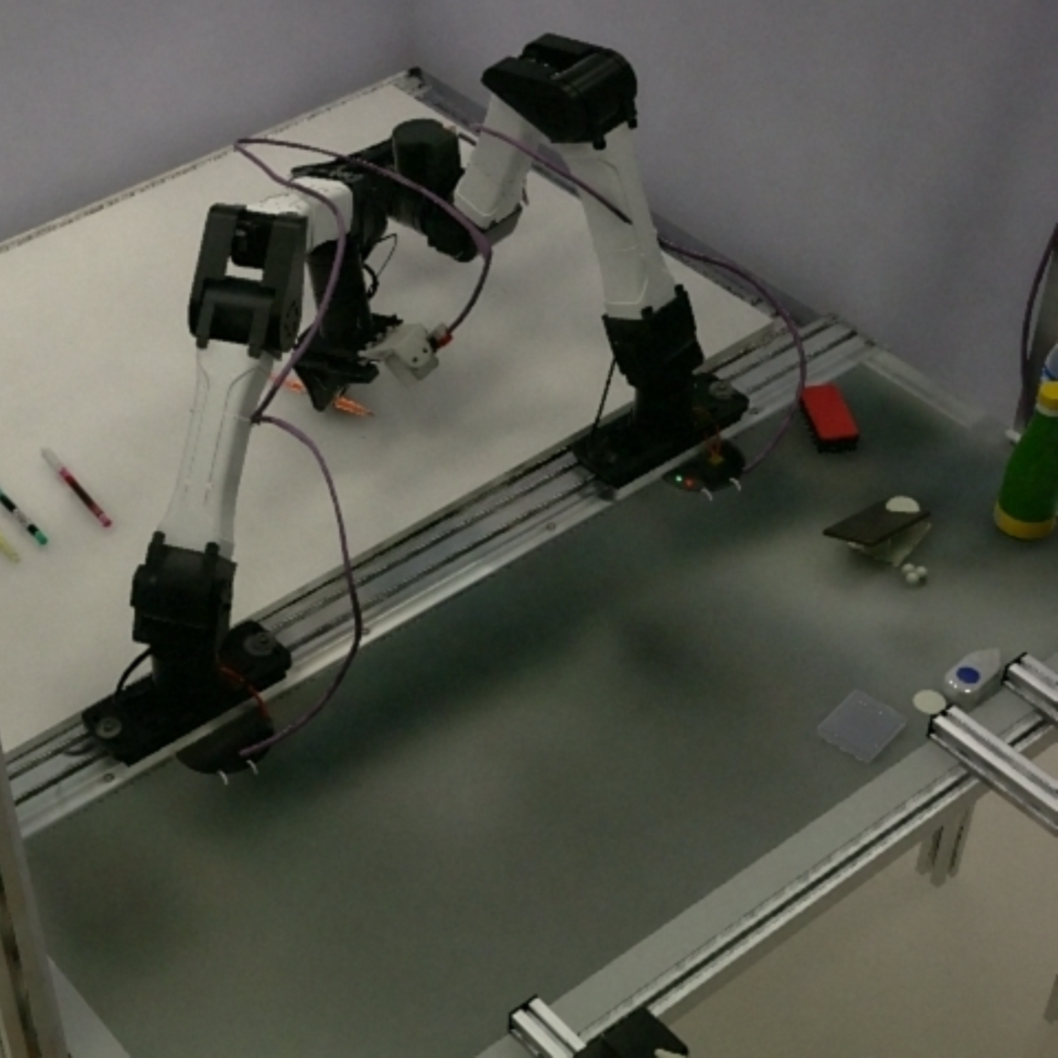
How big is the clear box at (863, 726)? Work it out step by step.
Real size ≈ 5.6 cm
Endpoints: (835, 709), (888, 741)
Apparent size = √((888 - 835)² + (741 - 709)²) = 62 px
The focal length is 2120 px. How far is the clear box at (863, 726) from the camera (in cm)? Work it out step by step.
Distance = focal length · real size / apparent size = 2120 · 5.6 / 62 = 191.5 cm
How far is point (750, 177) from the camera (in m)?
2.45
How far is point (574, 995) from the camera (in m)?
1.75
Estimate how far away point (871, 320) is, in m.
2.39
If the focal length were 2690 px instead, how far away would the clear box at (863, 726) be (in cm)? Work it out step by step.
Distance = focal length · real size / apparent size = 2690 · 5.6 / 62 = 243.0 cm
